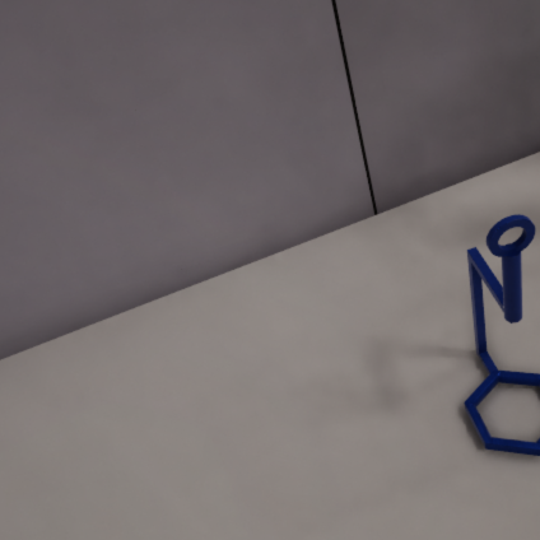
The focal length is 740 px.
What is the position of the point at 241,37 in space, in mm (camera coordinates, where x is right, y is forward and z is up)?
(-20, 528, 166)

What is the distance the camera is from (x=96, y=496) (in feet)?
1.743

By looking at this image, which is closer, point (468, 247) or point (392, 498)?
point (392, 498)

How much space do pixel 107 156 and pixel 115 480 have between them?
0.240 m

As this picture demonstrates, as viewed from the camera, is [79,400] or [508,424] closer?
[508,424]

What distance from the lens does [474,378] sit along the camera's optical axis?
0.520m

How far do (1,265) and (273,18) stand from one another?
28.9 cm

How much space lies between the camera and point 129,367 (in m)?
0.609

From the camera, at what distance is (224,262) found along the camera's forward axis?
0.661m

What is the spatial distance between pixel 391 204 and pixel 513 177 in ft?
0.355

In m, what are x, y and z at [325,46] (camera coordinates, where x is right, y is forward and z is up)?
(0.041, 0.551, 0.166)

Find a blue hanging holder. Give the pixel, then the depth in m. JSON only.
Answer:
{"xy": [475, 260], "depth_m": 0.453}

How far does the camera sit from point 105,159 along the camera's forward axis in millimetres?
561

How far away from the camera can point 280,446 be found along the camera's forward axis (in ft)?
1.711

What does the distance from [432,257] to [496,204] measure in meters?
0.079

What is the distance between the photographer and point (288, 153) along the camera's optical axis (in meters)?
0.604

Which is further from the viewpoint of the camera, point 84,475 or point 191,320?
point 191,320

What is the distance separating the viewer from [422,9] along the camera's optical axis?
0.554 metres
